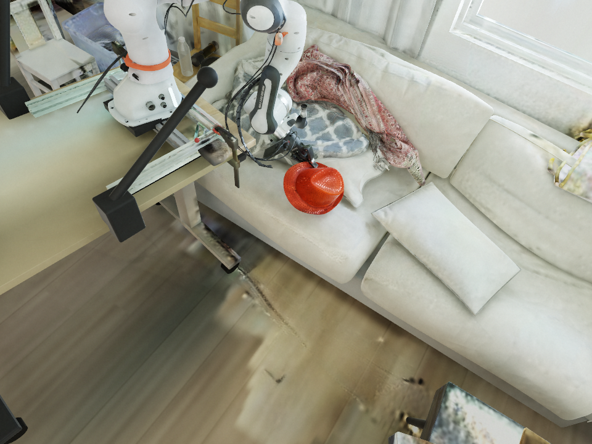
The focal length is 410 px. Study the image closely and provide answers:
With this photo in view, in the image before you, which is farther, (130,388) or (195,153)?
(130,388)

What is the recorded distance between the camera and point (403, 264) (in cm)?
152.4

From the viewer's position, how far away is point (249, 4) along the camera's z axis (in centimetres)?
100.8

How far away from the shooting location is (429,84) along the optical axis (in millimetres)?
1622

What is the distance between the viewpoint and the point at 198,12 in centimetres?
224.1

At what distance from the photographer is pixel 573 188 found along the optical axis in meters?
1.48

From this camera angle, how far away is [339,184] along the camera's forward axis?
60.62 inches

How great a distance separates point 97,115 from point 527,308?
165.0cm

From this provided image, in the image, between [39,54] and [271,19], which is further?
[39,54]

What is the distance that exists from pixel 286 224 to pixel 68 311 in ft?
3.26

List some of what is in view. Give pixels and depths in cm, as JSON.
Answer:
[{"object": "white couch pillow", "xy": [419, 214], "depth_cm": 157.7}, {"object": "white chair", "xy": [64, 61], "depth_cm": 224.3}, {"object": "cream back cushion", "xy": [439, 135], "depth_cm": 168.0}, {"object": "sofa cushion", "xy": [586, 230], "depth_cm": 151.5}, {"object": "hat", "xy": [304, 188], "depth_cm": 147.6}, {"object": "wooden chair", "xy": [219, 29], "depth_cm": 224.4}]

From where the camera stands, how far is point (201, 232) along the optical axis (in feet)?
6.21

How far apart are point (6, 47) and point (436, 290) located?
158.6 centimetres

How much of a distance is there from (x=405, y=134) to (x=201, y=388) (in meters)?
1.35

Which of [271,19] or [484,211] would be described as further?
[484,211]

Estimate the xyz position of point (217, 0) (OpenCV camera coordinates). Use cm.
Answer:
(-39.8, -114.2, 213.3)

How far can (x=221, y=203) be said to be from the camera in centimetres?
195.9

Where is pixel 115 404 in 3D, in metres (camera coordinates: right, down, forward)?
(-0.670, 0.684, 1.573)
